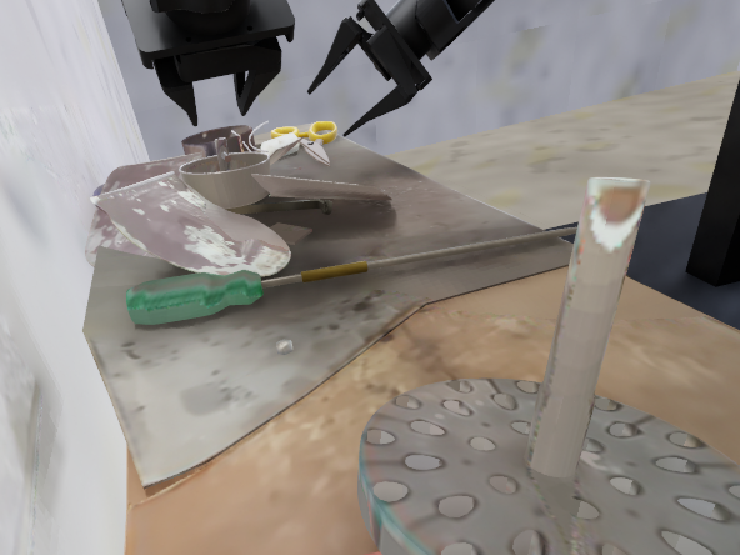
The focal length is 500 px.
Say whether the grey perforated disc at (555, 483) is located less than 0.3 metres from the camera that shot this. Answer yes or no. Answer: yes
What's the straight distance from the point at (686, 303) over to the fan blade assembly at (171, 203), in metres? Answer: The point at (686, 303) and the fan blade assembly at (171, 203) are 0.638 metres apart.
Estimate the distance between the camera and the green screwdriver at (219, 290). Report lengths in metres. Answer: Seen from the camera, the green screwdriver at (219, 290) lies at a depth of 0.345 metres.
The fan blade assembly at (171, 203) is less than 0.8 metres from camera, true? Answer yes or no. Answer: yes
